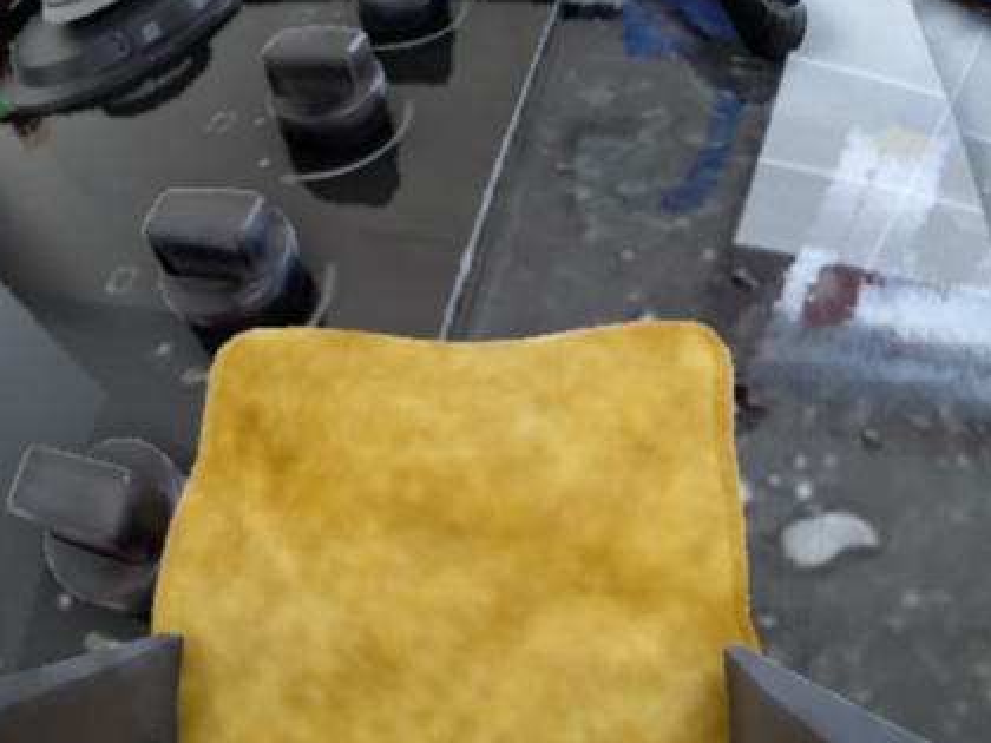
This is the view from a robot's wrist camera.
[request] Distance, please: fingertips to the gas knob located at (x=230, y=255). Answer in centimeters.
[reply] 11.4
